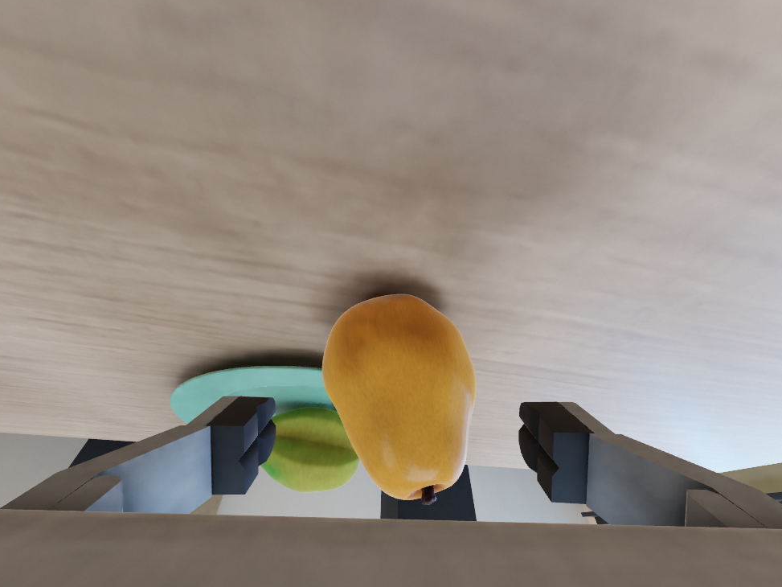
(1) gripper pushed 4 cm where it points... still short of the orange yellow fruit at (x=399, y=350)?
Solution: no
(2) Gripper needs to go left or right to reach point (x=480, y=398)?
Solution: right
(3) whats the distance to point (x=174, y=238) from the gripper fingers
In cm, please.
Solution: 11.9 cm
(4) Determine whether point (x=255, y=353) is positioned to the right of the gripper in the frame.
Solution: no
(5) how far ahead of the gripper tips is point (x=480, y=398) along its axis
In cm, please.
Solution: 15.3 cm
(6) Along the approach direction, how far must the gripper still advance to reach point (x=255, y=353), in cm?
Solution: 10.1 cm
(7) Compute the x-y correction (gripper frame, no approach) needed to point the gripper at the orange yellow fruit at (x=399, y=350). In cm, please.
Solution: 0.1 cm to the right and 1.6 cm up
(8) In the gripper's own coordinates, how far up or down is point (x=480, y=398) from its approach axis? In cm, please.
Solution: 7.4 cm down
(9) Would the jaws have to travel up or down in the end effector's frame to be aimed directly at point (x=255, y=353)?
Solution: down
